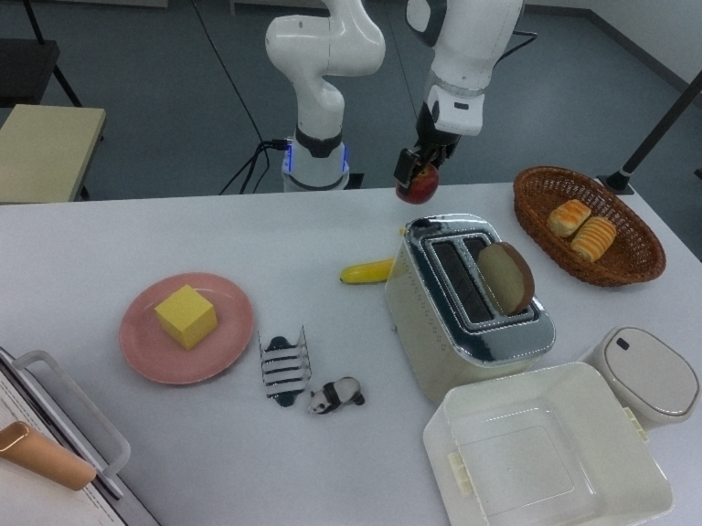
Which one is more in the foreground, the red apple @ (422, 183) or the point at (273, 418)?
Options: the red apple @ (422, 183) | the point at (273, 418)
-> the point at (273, 418)
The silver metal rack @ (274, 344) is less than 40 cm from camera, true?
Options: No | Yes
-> No
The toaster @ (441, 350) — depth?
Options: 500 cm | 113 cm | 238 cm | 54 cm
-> 54 cm
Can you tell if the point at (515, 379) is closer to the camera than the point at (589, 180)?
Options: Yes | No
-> Yes
